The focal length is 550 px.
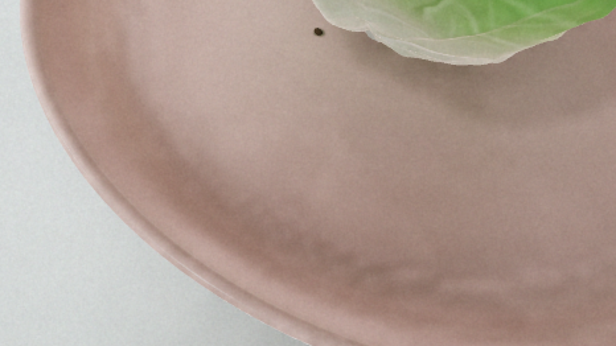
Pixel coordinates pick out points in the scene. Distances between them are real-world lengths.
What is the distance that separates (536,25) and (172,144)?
7.7 cm

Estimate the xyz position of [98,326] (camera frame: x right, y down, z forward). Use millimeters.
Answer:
(-58, 42, 153)

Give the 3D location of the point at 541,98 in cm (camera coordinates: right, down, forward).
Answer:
(5.9, -2.0, 14.8)

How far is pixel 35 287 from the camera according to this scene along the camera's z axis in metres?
0.16

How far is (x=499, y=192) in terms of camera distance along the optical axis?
0.13 m

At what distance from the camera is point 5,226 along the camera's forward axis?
0.535 ft

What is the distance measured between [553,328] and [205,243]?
63mm

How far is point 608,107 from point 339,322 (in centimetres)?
10.0

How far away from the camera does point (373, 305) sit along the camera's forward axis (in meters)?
0.10

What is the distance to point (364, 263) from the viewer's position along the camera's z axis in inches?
4.60

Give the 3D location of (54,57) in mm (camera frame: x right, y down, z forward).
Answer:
(-54, -25, 110)

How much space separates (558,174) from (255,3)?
8.9cm

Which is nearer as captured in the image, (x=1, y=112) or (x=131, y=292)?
(x=131, y=292)

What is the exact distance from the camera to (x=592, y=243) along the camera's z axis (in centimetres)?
12.7

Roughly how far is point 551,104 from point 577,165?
18mm

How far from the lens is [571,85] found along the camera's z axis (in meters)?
0.15

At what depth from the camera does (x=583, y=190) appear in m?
0.14

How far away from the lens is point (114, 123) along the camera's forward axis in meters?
0.11
